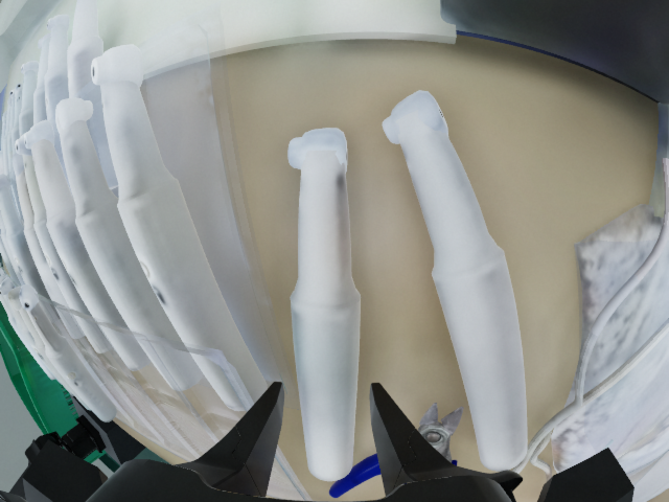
1. Quick one: the white cylindrical handle at (325, 435) or the spot at (111, 442), which is farther out from the camera? Answer in JSON.
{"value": "spot at (111, 442)"}
2. Estimate how far from the lens the white cord at (612, 304) is. Answer in metres. Answer in JSON.
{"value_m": 0.087}
3. From this vantage point, how far off is the spot at (117, 228), in metres? Answer in JSON.
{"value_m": 0.126}
